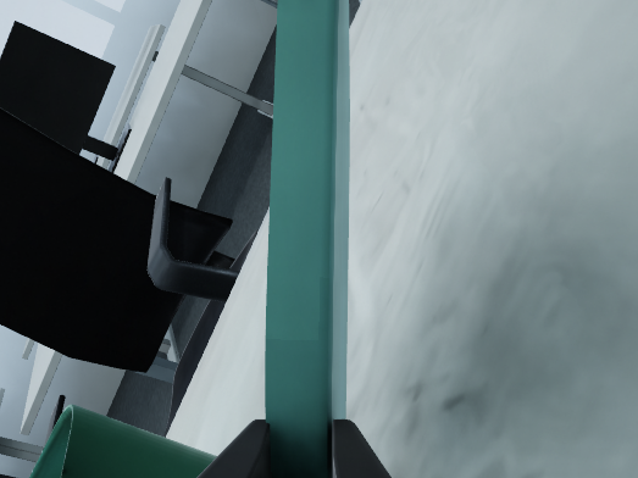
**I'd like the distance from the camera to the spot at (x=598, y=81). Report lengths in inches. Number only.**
12.8

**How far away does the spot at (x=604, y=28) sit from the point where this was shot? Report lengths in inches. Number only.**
13.2

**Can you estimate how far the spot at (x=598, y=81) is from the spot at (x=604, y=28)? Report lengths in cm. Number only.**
2.9

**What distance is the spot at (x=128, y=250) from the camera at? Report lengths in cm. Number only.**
143.3

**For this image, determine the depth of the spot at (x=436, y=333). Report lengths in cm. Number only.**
36.9

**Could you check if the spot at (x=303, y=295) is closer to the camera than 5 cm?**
no

